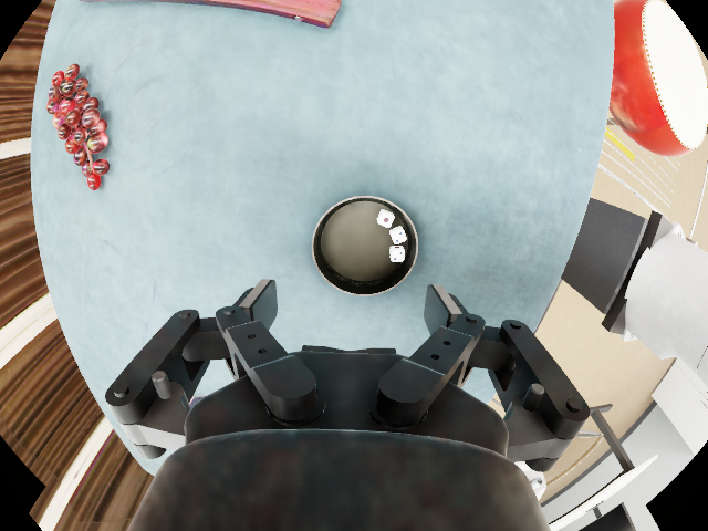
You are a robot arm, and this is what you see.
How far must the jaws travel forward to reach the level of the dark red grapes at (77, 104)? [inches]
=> Still 1.9 in.
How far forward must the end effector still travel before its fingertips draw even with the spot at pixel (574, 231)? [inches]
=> 3.3 in.
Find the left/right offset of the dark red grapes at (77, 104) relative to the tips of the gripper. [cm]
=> 27.5 cm to the left, more or less.
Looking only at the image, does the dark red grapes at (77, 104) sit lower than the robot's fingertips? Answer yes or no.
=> No.
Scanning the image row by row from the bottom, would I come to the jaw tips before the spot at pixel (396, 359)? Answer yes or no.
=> No.
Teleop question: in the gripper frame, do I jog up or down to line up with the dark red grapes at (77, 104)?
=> In gripper coordinates, pointing straight at the dark red grapes at (77, 104) requires the gripper to move up.
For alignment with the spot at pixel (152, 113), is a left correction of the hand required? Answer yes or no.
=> Yes.
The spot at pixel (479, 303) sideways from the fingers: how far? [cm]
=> 12.4 cm to the right to line up with the spot at pixel (479, 303).
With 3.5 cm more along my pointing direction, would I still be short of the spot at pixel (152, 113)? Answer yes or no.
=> Yes.
